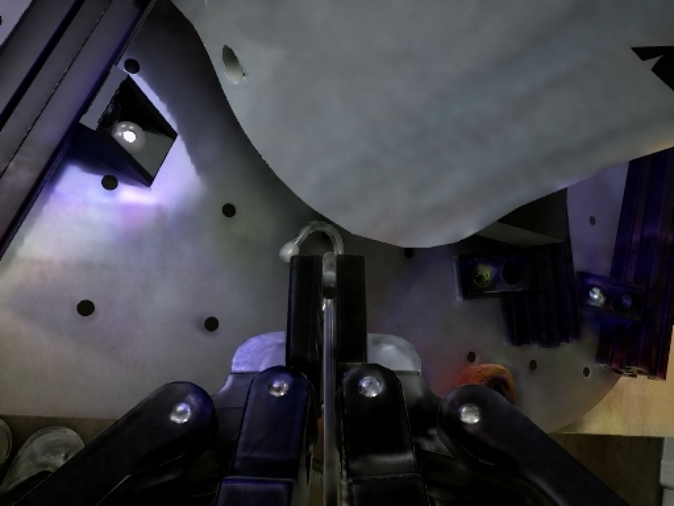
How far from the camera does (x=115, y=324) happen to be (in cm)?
17.7

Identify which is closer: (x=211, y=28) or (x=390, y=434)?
(x=390, y=434)

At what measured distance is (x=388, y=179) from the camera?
152mm

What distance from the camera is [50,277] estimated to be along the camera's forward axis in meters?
0.169

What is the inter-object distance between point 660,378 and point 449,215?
19.1cm

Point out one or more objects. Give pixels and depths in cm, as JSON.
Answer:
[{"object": "hook", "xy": [304, 232], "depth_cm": 20.8}]

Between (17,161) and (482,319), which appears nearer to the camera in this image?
(17,161)

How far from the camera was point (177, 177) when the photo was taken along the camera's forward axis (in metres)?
0.191

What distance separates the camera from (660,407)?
33.3 cm

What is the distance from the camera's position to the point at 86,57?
15.6 cm

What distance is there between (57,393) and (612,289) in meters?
0.262

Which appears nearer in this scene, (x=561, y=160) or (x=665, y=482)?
(x=561, y=160)

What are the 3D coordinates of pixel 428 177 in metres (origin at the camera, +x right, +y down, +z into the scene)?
(0.024, -0.020, 0.146)

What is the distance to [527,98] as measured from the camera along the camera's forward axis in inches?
4.42

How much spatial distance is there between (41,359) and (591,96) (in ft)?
0.526

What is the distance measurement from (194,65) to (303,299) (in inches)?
4.35

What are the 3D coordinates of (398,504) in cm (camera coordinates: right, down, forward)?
(0.9, 3.9, 8.7)

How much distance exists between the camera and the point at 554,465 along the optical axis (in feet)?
0.312
